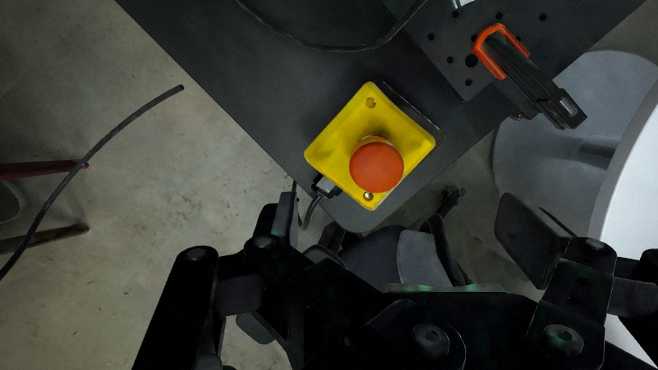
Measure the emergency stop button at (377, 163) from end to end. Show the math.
Physical span ~ 3.6 cm
Edges: (356, 184), (394, 147)
Span in pixels = sqrt((394 - 356)**2 + (184 - 147)**2) = 53 px
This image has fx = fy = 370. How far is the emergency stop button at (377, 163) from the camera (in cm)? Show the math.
Depth = focal length * physical span / span in pixels = 370 * 3.6 / 53 = 25.1 cm
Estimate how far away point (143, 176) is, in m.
1.203
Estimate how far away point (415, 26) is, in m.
0.309
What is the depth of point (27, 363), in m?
1.393
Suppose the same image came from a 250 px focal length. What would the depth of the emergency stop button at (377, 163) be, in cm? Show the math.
Depth = focal length * physical span / span in pixels = 250 * 3.6 / 53 = 17.0 cm
